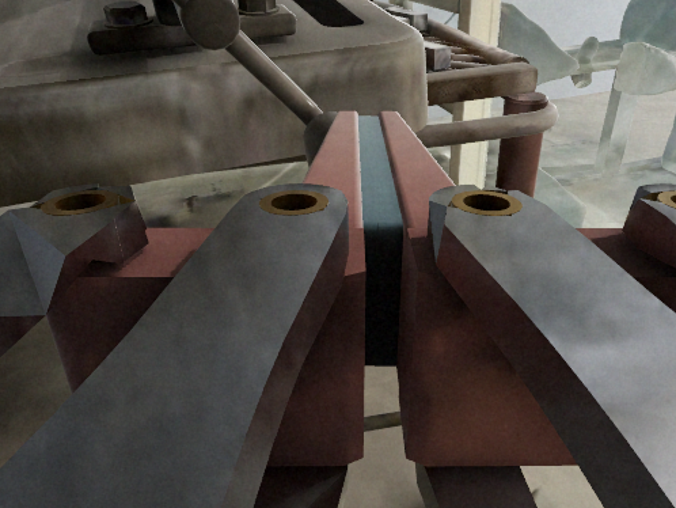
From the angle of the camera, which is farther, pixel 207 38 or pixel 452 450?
pixel 207 38

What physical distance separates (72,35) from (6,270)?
23.2 centimetres

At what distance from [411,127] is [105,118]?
0.128 meters

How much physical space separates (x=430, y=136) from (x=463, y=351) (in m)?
0.265

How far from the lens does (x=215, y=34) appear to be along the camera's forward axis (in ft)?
0.462

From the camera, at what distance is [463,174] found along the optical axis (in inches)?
31.64

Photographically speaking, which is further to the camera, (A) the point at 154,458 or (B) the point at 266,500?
(B) the point at 266,500

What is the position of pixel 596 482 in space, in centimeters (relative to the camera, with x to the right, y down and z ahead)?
(1.1, 1.0, 2.1)

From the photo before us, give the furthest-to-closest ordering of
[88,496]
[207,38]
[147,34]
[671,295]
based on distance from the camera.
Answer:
[147,34] > [207,38] > [671,295] > [88,496]

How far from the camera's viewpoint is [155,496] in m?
0.018

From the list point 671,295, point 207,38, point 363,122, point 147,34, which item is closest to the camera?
point 671,295

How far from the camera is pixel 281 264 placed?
3.3 centimetres

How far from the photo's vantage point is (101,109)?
0.596ft

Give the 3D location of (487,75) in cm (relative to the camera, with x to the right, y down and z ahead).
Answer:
(9.2, -10.9, 29.7)

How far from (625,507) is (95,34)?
21.8 cm

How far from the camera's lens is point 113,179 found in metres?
0.196

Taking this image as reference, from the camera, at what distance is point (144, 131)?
190mm

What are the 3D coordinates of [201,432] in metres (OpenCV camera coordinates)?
(-0.005, 0.007, 0.020)

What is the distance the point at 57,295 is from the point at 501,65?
0.326 meters

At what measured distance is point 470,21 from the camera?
0.676 metres

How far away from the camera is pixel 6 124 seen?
17.6 centimetres

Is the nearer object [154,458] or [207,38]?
[154,458]

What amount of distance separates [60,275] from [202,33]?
12.4cm
